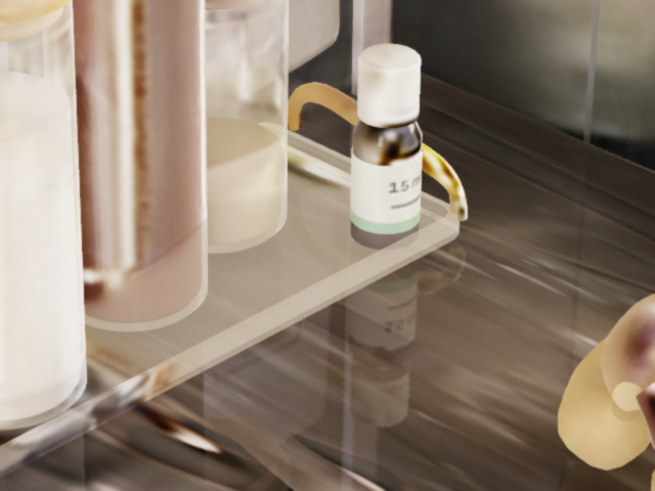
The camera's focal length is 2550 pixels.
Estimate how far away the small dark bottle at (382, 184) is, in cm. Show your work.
True span ≈ 2.6 cm
Edge pixels: (351, 183), (420, 186)
Apparent span = √((420 - 351)² + (186 - 183)²) = 69 px
Distance from the camera = focal length × true span / apparent span = 2550 × 2.6 / 69 = 96.1 cm
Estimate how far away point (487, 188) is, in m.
1.015
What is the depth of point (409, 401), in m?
0.881
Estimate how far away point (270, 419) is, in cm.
87.0
